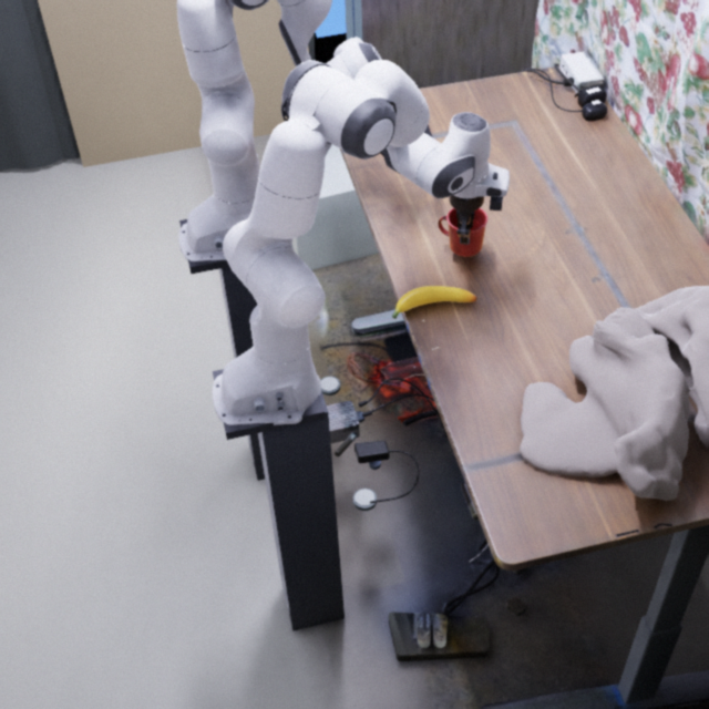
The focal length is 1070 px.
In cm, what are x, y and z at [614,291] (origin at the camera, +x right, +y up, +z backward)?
(58.0, 14.0, -240.1)

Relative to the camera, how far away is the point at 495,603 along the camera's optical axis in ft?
9.386

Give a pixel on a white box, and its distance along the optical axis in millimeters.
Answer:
(575, 63), 2926 millimeters

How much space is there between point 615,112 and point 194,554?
5.441 feet

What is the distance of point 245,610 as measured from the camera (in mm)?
2870

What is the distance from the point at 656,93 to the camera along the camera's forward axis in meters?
2.615

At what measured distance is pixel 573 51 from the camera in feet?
9.953

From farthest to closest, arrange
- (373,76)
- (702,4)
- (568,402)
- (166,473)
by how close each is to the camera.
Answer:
(166,473), (702,4), (568,402), (373,76)

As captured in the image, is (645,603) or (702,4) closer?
(702,4)

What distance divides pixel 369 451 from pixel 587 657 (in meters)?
0.771

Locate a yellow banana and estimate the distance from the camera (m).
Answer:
(425, 296), 2.365 m

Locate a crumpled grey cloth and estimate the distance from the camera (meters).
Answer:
[625, 378], 2.077 meters

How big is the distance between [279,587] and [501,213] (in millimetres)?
1166

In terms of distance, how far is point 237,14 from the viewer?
3872 millimetres

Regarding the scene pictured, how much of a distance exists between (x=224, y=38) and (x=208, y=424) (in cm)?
146.1

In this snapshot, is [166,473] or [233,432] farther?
[166,473]

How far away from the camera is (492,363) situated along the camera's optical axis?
7.446 feet

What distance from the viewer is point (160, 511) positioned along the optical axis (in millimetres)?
3092

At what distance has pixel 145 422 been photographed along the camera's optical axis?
3.313 metres

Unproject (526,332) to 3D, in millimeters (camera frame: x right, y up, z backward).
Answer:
(373, 47, -2326)
